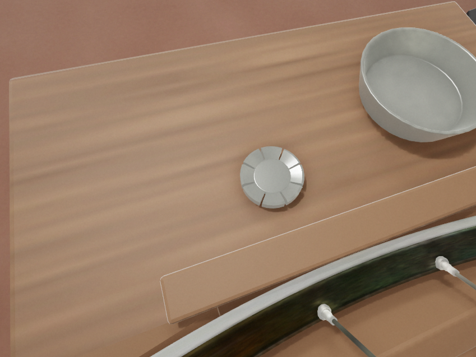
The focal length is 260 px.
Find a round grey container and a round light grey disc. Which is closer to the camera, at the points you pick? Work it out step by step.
Round grey container: at (406, 89), depth: about 21.0 cm
Round light grey disc: at (289, 175), depth: about 17.1 cm
Depths: 17.1 < 21.0
Closer: round light grey disc
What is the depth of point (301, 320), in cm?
12.0
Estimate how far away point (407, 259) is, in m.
0.138
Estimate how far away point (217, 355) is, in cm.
10.7
